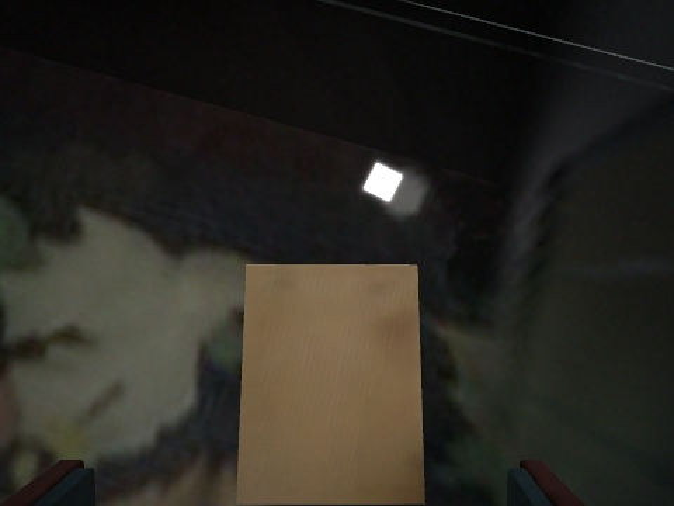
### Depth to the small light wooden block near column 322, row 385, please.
109 mm from the camera.

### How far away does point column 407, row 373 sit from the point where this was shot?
Somewhere near 108 mm.

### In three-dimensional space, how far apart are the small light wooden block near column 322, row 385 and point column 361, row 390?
I'd say 13 mm.

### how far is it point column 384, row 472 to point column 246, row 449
Best guess: 46 mm.

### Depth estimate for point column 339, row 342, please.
Roughly 110 mm from the viewpoint.

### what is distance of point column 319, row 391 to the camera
109 mm, roughly.

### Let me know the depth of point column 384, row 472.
I'd estimate 105 mm.

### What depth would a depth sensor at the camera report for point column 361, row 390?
Somewhere near 108 mm.

